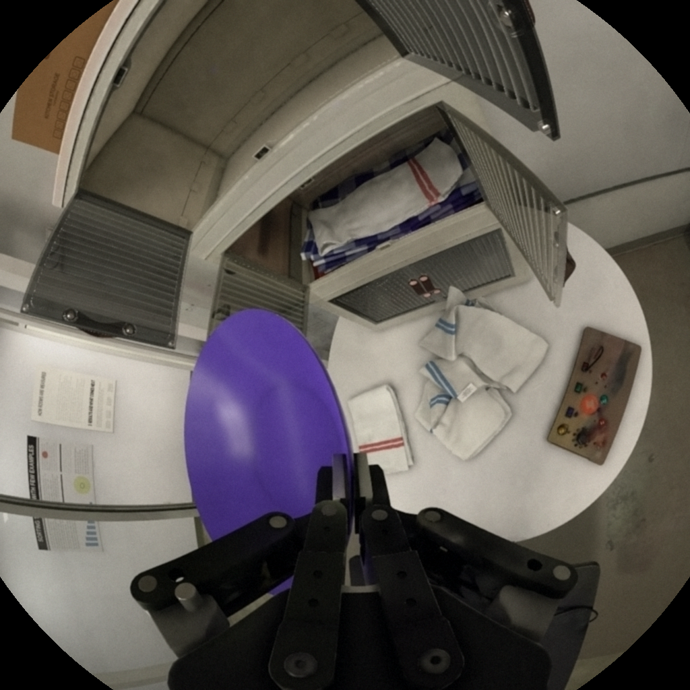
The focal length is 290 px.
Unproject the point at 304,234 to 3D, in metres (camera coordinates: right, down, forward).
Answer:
(-0.100, -0.276, 0.677)

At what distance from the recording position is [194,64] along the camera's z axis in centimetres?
27.8

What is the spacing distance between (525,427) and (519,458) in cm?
7.1

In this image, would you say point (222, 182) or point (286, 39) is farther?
point (222, 182)

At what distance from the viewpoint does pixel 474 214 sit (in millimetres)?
380

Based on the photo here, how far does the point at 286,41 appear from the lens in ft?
0.915

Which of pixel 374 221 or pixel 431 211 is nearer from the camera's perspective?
pixel 431 211

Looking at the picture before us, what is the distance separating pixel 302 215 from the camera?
693 millimetres

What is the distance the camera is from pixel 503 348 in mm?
544

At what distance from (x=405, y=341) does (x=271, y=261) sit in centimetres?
41.2

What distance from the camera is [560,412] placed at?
470mm

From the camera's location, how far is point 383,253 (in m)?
0.476

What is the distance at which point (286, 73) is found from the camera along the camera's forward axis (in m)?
0.343

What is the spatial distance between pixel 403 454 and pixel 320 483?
2.091 feet

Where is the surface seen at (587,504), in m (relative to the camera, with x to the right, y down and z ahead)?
(0.519, 0.342, 0.389)

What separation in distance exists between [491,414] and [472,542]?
1.933ft

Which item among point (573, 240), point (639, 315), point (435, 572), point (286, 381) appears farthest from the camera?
point (573, 240)

